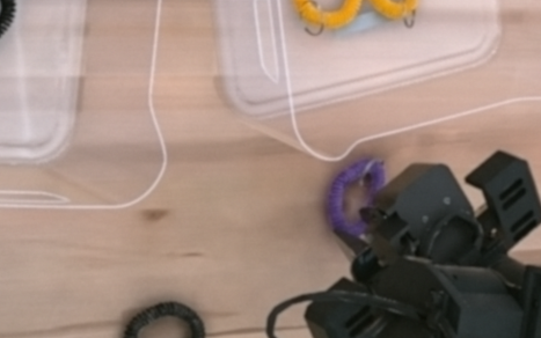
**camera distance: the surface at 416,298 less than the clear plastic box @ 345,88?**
yes

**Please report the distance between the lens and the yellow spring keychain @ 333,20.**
1.52 m

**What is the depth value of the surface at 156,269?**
1.49 m

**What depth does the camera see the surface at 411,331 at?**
1.34 m

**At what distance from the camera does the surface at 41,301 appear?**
1.45 m

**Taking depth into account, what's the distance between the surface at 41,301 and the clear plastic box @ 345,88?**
0.26 m

